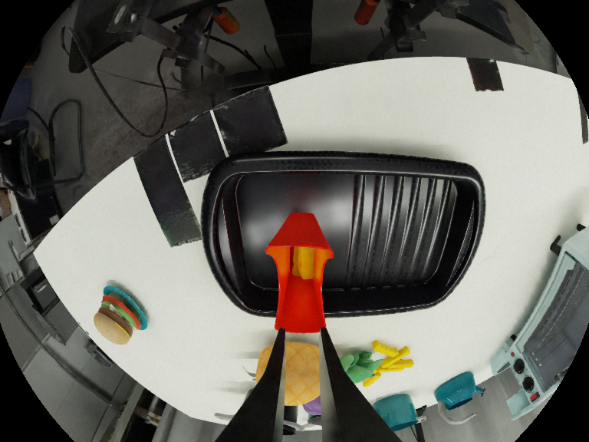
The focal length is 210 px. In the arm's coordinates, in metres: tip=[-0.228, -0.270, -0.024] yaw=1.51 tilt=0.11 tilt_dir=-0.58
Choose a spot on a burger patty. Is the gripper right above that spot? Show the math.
Burger patty: at (120, 320)
Where the gripper would land: (304, 258)
Offset right in the picture ≈ -0.262 m
Offset up in the picture ≈ -0.127 m
Picture right, in the arm's axes = (cos(yaw), sin(yaw)) = (cos(1.51), sin(1.51)) = (0.061, 0.998)
Picture up, in the arm's axes = (-sin(yaw), cos(yaw)) = (-0.998, 0.061)
Move = offset right · picture right + offset up · picture up = -0.262 · (0.061, 0.998) + (-0.127) · (-0.998, 0.061) = (0.111, -0.269) m
Goal = tip + move = (-0.228, -0.270) + (0.111, -0.269) = (-0.117, -0.539) m
Distance to move = √(0.111² + (-0.269)²) = 0.291 m
Lined up (within 0.02 m)? 0.291 ≥ 0.02, so no
